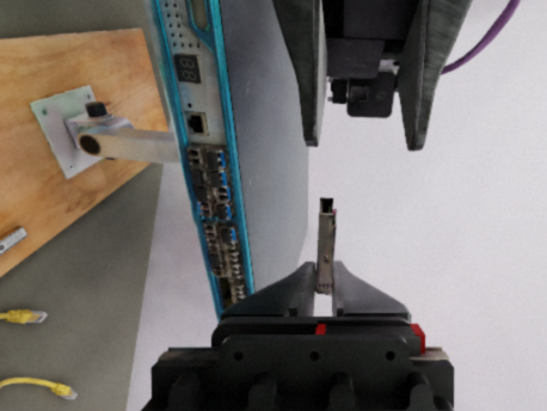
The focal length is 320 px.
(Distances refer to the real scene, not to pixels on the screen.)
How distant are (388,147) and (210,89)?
0.503 metres

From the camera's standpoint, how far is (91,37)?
0.516m

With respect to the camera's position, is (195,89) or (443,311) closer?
(195,89)

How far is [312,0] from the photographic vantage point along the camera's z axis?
149mm

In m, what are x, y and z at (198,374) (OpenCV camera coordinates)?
(-0.018, 0.044, 0.089)

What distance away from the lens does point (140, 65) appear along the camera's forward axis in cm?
62.2

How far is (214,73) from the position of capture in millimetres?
210

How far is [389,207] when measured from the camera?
1.996ft

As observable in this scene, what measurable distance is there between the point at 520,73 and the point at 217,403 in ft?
2.671

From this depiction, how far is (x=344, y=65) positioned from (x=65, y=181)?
417 millimetres

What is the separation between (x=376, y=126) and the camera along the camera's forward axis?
2.116ft

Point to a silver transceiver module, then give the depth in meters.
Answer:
(325, 274), 0.164 meters

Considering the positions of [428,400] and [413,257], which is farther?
[413,257]

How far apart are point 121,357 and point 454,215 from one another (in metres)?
0.669

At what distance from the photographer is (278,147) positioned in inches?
13.53

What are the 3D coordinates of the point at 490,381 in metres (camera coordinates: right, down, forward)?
(0.393, 0.317, 0.512)

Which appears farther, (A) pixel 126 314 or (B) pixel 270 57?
(A) pixel 126 314

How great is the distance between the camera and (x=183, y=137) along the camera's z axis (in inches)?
9.35
